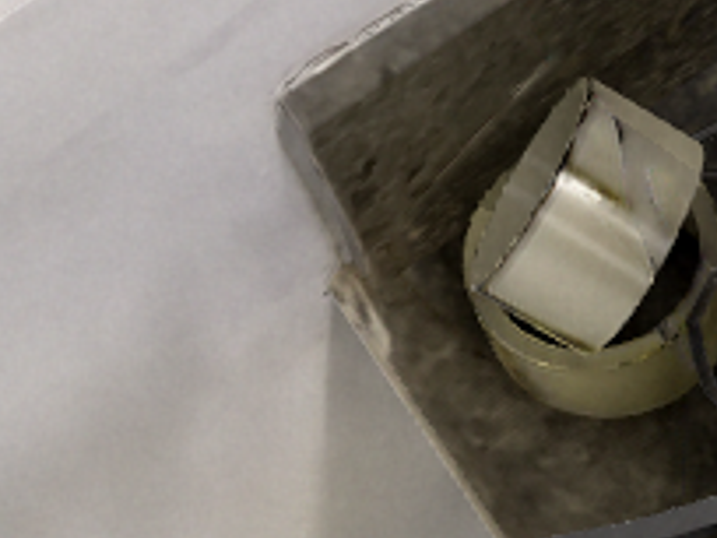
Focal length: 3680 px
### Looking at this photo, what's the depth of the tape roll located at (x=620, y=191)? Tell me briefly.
About 1.26 meters from the camera.

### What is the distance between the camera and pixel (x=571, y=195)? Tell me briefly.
Roughly 1.26 meters.

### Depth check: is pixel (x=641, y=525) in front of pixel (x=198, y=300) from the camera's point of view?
yes

